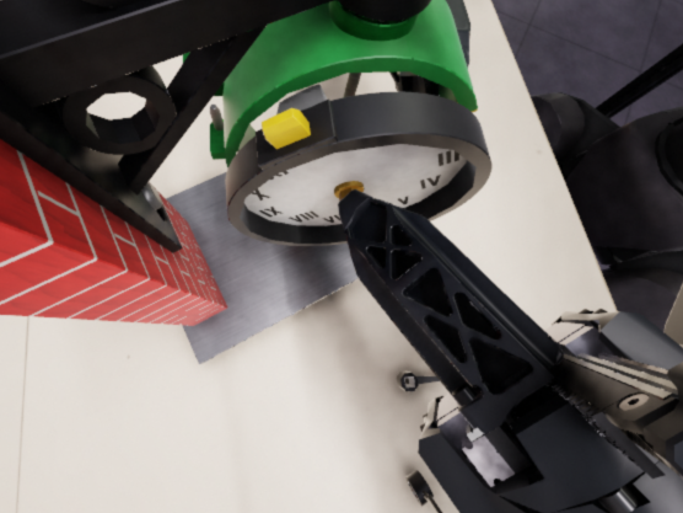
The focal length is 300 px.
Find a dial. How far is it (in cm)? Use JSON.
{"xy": [292, 190], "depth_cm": 11.6}
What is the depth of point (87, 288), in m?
0.07
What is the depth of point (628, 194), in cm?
28.9
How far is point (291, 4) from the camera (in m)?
0.06
